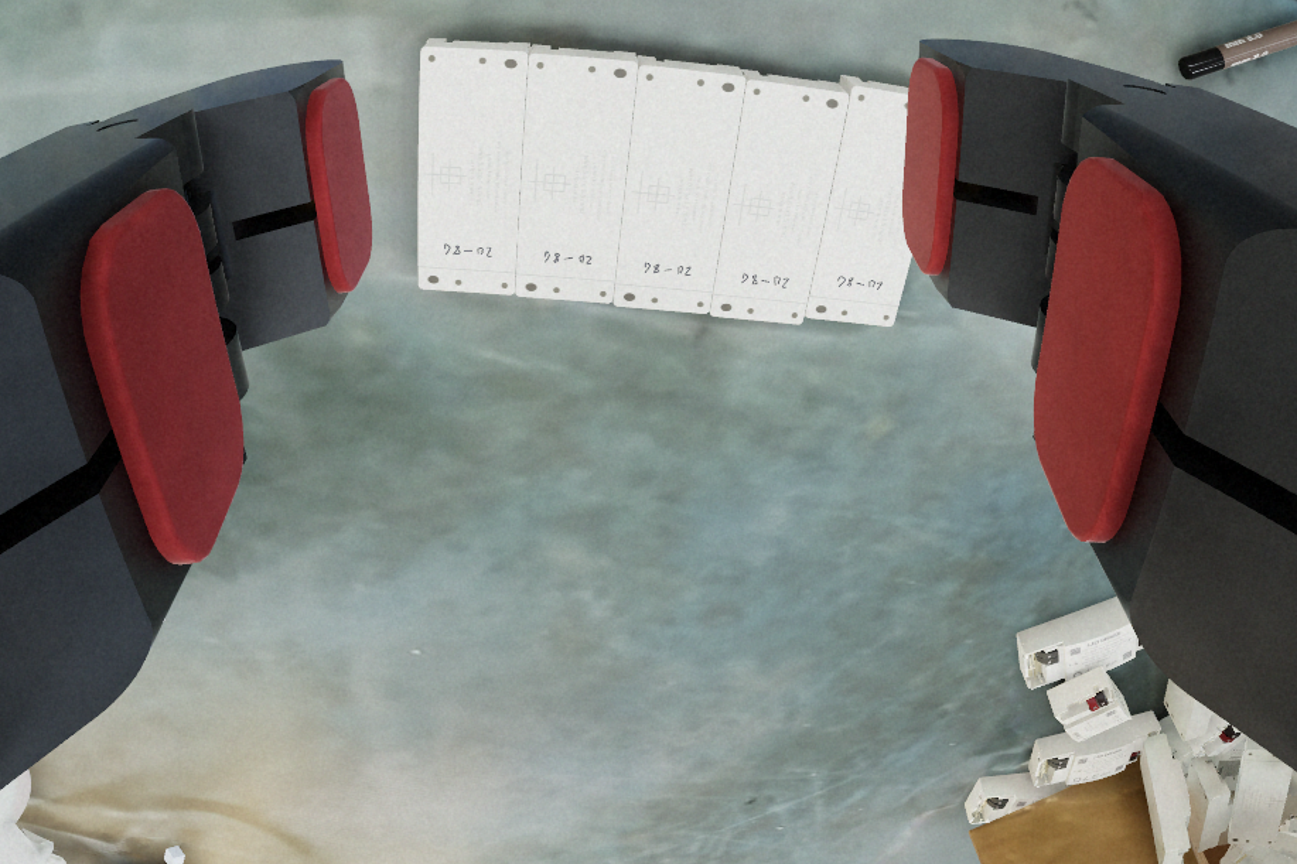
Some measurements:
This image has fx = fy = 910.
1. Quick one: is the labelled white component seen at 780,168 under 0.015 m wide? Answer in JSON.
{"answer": false}
